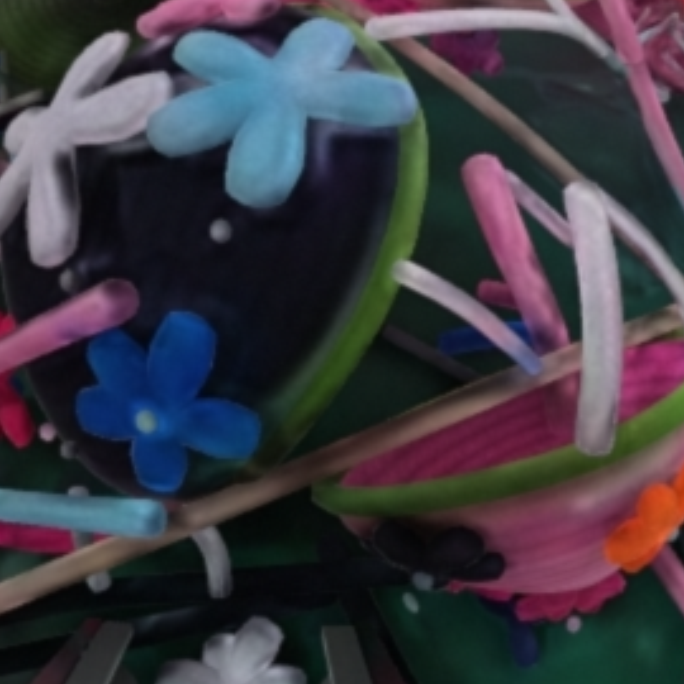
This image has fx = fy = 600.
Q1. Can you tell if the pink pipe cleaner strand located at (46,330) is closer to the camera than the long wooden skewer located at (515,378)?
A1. yes

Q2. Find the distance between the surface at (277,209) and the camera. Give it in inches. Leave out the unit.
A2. 4

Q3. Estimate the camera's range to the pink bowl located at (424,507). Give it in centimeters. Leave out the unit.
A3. 10

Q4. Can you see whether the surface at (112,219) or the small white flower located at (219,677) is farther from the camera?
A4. small white flower located at (219,677)

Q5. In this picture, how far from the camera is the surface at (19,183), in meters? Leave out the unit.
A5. 0.11

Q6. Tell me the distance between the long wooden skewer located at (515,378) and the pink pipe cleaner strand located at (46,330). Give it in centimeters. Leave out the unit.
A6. 10

